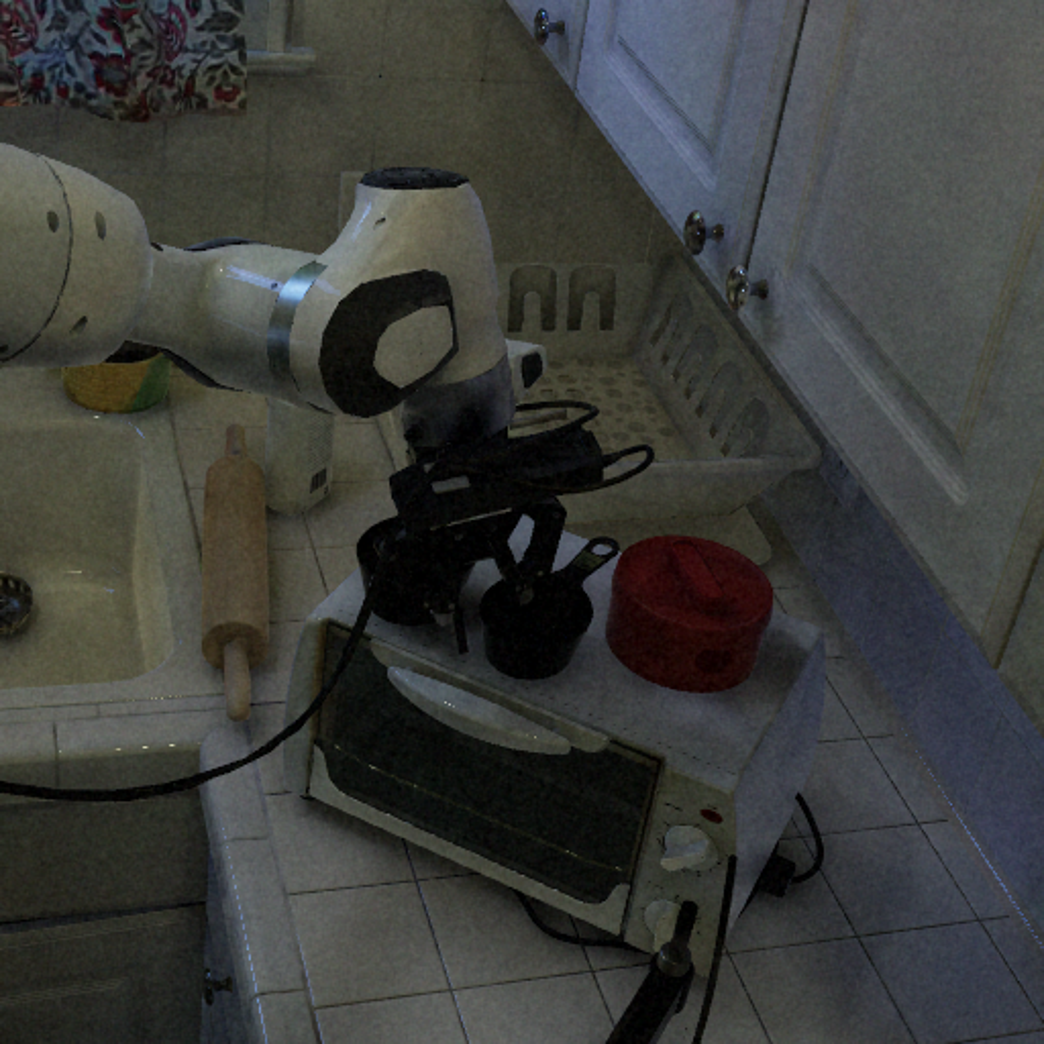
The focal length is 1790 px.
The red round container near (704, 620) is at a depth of 4.3 feet.
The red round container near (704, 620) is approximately 0.4 feet in width.
